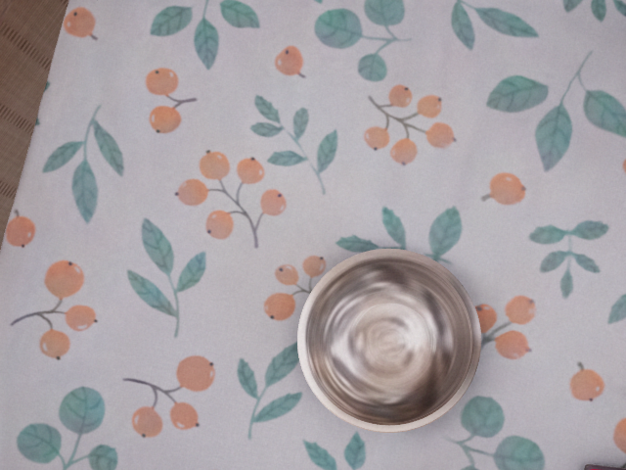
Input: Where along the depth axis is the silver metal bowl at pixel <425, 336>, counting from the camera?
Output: approx. 118.4 cm
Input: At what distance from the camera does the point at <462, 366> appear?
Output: approx. 114.9 cm
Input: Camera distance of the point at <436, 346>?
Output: approx. 118.1 cm
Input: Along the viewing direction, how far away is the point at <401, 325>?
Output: approx. 118.6 cm
